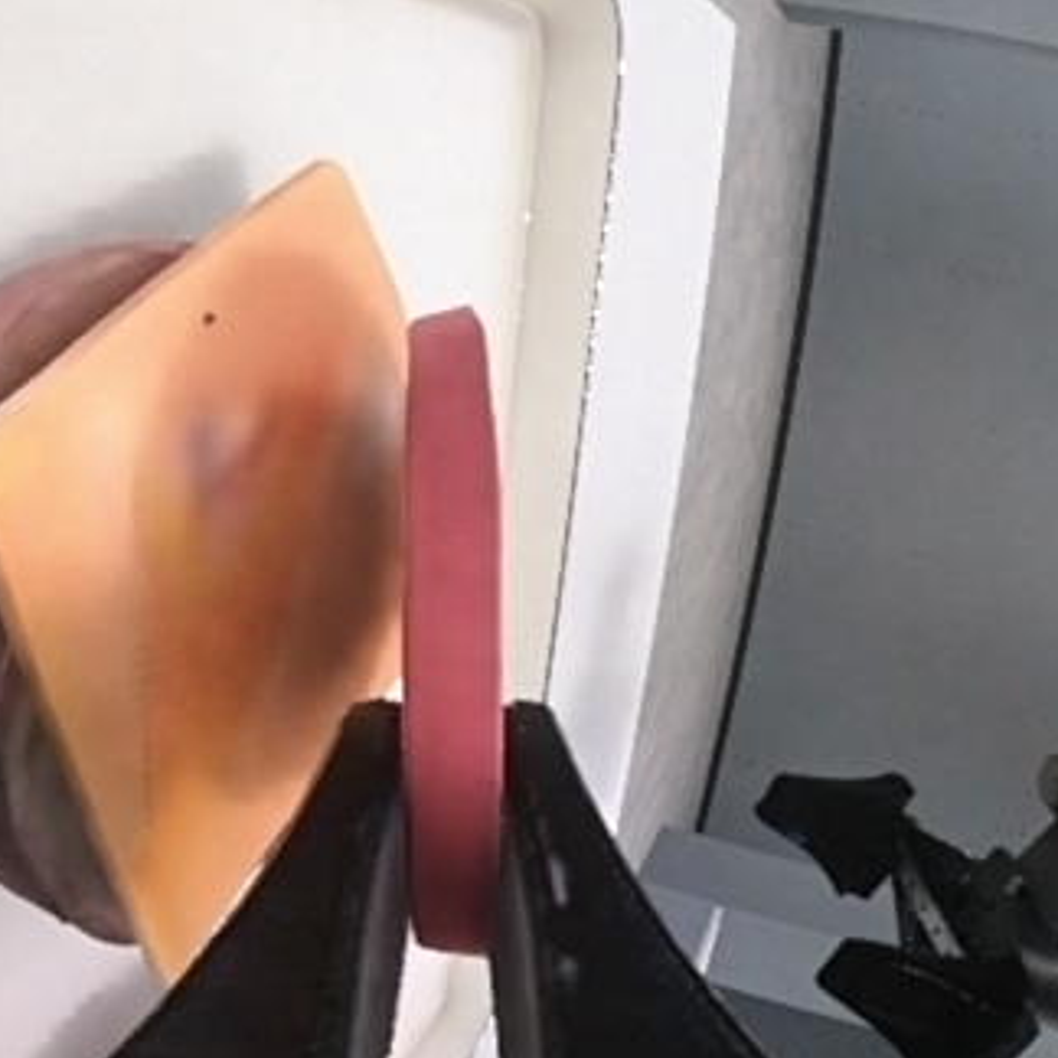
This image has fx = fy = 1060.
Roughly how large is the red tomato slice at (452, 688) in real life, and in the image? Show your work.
True size ≈ 6.6 cm
Edge pixels: (452, 307), (452, 953)
Apparent size = 953 - 307 = 646 px
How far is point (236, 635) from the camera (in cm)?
13.6
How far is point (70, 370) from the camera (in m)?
0.097
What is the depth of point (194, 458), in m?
0.121
